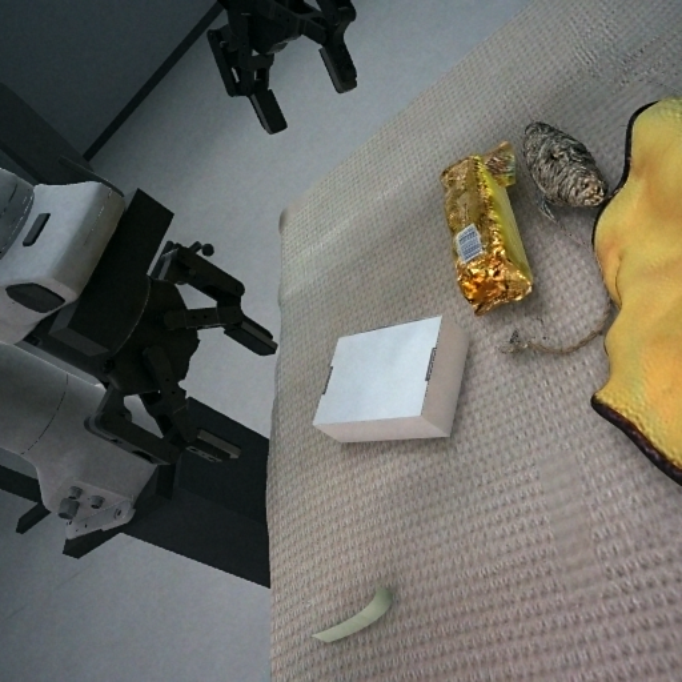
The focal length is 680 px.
Question: How long would a straight line from the pale green strip @ 357,621 to the white box @ 414,364 be in mm? Use a full sentence.
Answer: The vector from the pale green strip @ 357,621 to the white box @ 414,364 has a length of 204 millimetres.

Question: Is the white box @ 414,364 or is the spot at pixel 303,219 the farther one from the camera? Use a full sentence.
Answer: For the white box @ 414,364 versus the spot at pixel 303,219, the deeper object is the spot at pixel 303,219.

Question: How distant is the gold foil package @ 474,244 from the spot at pixel 608,522 in mm? Use a full sentence.
Answer: Going straight from the spot at pixel 608,522 to the gold foil package @ 474,244 covers 250 millimetres.

